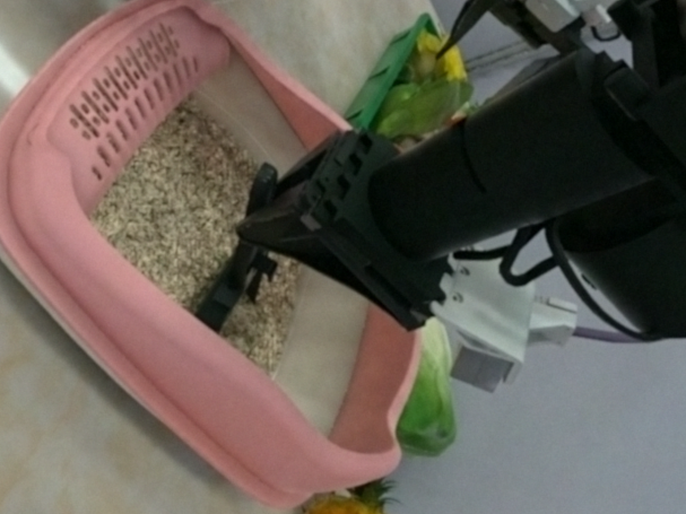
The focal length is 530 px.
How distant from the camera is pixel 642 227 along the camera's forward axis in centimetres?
24.5

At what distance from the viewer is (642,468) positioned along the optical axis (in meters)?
0.597

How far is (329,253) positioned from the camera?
320 millimetres

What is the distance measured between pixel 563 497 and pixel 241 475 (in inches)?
14.46

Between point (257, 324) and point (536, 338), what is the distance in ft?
0.787

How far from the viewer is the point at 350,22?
79.8 centimetres

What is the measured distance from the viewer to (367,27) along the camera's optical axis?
844mm

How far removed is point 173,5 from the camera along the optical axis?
13.72 inches

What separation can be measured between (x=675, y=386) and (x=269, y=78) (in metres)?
0.505

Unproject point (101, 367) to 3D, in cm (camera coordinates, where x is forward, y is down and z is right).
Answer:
(37.1, 8.3, -18.2)

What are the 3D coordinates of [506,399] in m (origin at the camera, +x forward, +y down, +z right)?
(0.701, 0.160, 0.172)

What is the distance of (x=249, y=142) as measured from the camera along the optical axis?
1.623 feet

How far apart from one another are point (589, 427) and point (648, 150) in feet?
1.593

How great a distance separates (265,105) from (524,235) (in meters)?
0.278

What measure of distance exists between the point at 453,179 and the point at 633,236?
0.068 m

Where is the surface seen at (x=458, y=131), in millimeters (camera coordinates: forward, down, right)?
(264, -59, 48)

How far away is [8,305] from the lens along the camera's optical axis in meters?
0.314

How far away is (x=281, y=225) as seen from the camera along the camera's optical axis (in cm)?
31.6
